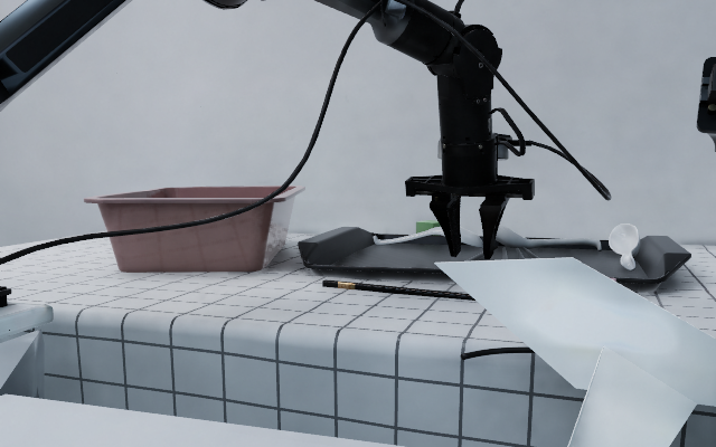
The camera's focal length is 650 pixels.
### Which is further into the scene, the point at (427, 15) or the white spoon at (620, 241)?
The white spoon at (620, 241).

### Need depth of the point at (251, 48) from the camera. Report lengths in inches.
~44.7 in.

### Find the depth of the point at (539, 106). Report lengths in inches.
~39.1 in.

